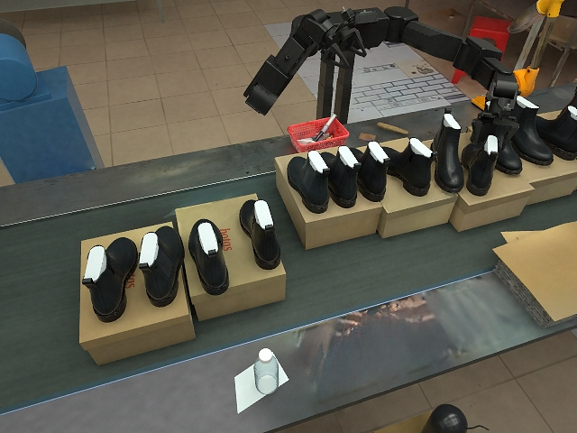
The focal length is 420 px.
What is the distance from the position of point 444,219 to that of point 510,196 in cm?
21.7

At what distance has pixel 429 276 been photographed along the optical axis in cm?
129.4

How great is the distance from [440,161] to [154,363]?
41.80 inches

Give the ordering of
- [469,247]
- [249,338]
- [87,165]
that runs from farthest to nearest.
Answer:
[87,165], [469,247], [249,338]

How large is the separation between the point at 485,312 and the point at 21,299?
1.327m

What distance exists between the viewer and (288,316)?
1.192 metres

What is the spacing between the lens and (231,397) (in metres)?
1.021

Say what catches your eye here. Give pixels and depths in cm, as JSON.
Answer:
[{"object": "black leather boot", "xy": [479, 179], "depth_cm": 132.4}, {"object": "shoe box", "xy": [416, 216], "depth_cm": 136.9}]

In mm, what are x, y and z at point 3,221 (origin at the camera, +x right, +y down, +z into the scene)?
(-953, 17, 1414)

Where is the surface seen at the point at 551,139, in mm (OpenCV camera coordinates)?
(944, -277, 1520)

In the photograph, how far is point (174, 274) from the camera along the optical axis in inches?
42.39

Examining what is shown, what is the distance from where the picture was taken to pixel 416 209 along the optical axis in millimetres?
1338

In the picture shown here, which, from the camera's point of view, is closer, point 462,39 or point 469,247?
point 469,247

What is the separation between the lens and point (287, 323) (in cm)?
117.6

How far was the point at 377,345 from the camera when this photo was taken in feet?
3.677

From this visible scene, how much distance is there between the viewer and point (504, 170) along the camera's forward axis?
1428 millimetres

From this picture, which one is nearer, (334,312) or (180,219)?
(334,312)

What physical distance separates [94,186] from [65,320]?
0.554m
